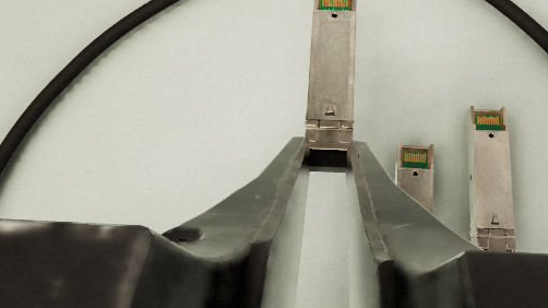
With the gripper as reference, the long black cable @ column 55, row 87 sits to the left.
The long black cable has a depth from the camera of 21.1 centimeters.
